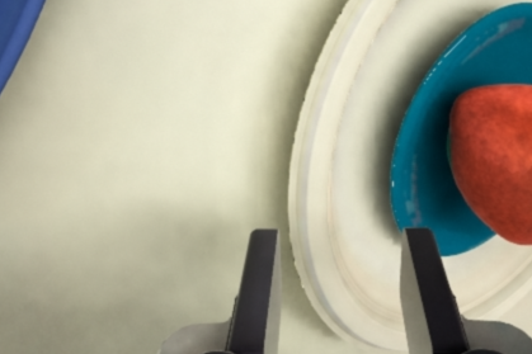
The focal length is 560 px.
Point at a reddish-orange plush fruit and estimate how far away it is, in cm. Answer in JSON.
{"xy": [507, 179], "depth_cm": 16.4}
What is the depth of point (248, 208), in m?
0.17
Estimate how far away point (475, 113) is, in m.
0.17
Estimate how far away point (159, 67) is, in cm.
14.0
